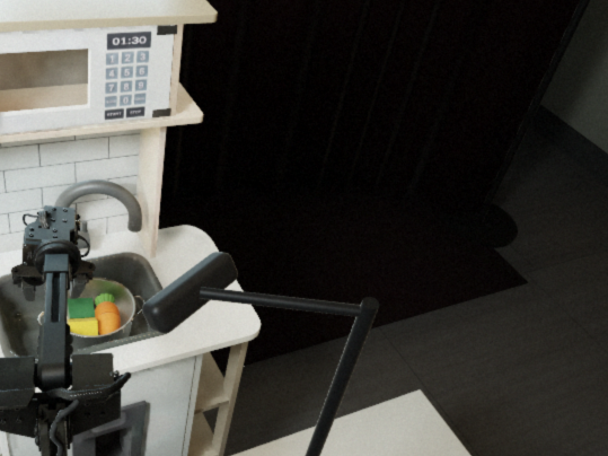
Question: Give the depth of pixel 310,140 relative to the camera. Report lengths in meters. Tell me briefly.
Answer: I'd say 2.18 m.

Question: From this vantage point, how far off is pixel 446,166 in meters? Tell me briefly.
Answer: Looks like 2.27 m.

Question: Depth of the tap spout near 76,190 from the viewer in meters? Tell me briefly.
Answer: The camera is 0.96 m from the tap spout near 76,190.

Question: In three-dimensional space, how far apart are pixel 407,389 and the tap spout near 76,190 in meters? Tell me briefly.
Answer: My estimate is 1.05 m.

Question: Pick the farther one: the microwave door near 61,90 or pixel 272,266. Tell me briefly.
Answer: It's pixel 272,266.

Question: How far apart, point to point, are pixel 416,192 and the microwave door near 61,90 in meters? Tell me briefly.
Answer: Estimated: 1.70 m.

